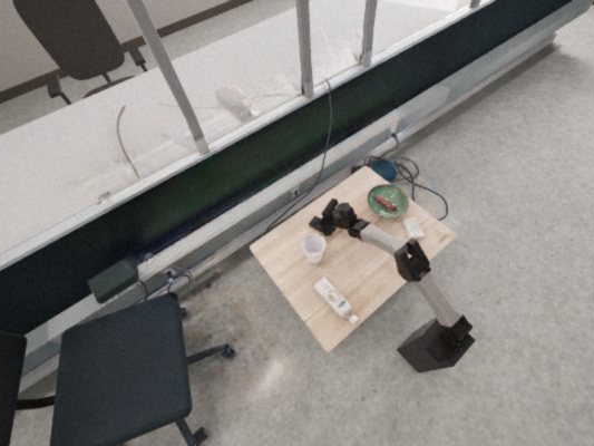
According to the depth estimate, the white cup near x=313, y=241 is 1239mm from the camera.
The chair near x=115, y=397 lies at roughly 1025mm from the camera.
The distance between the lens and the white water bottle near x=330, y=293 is 1132mm.
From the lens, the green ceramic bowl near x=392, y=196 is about 1406mm away.
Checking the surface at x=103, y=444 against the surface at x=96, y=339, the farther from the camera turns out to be the surface at x=96, y=339.
